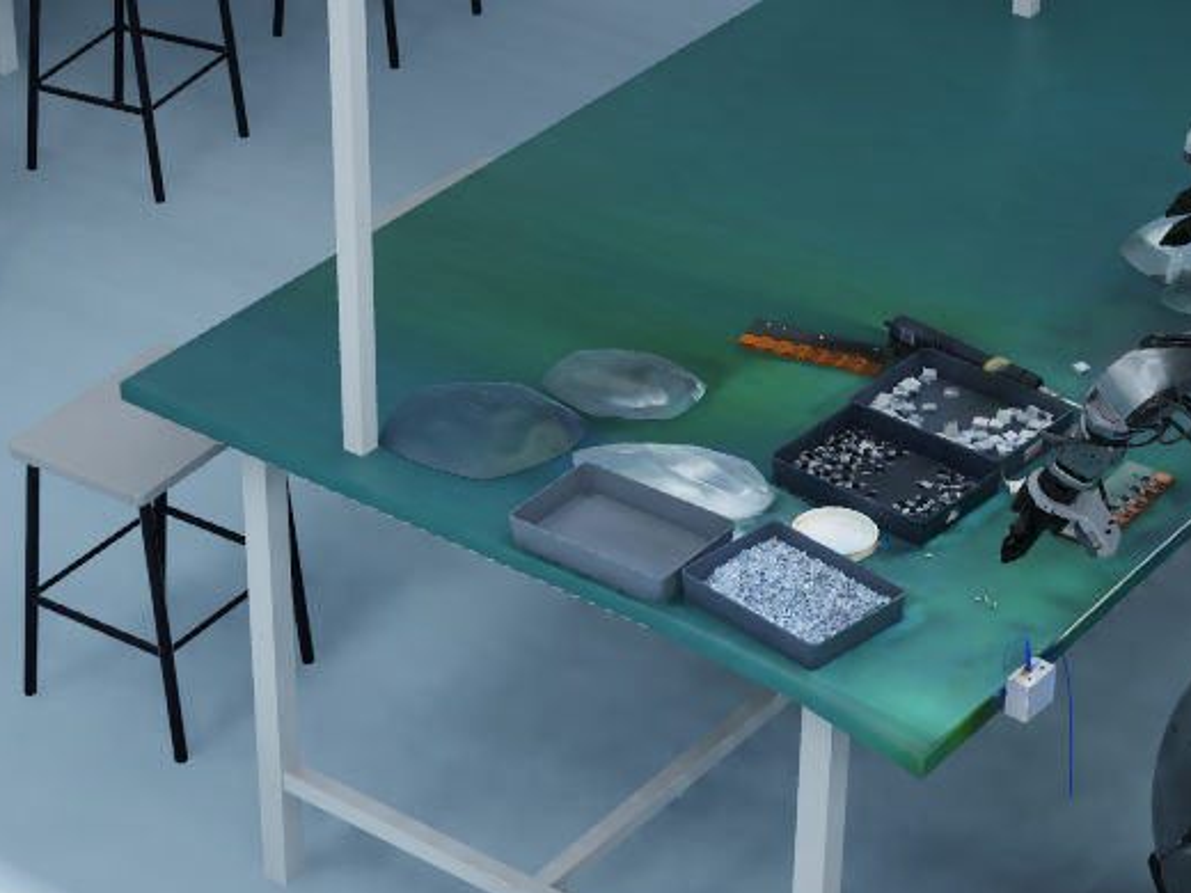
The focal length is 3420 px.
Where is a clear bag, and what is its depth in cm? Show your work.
Position in the image: (585, 390)
Endpoints: (542, 379), (705, 389)
Apparent span = sqrt((705 - 542)**2 + (389 - 379)**2) = 163 px
True span ~ 20.0 cm
Depth = focal length * true span / apparent span = 3420 * 20.0 / 163 = 419.6 cm
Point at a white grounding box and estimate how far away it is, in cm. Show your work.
Position in the image: (1038, 681)
Endpoints: (1005, 713), (1053, 666)
Apparent span = sqrt((1053 - 1005)**2 + (713 - 666)**2) = 67 px
True span ~ 7.2 cm
Depth = focal length * true span / apparent span = 3420 * 7.2 / 67 = 367.5 cm
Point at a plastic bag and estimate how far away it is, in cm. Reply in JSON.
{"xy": [500, 424], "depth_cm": 409.8}
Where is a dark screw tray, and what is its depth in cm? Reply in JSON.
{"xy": [727, 612], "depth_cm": 376.3}
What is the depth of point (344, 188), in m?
3.902
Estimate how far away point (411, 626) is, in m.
5.071
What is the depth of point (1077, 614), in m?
3.772
